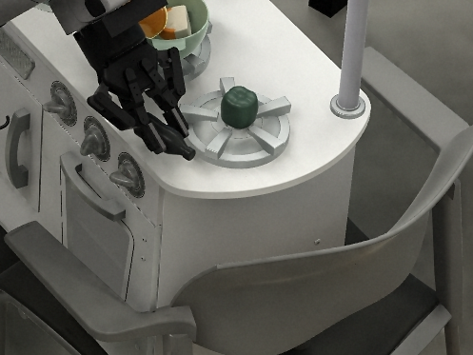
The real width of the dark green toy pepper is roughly 0.05 meters.
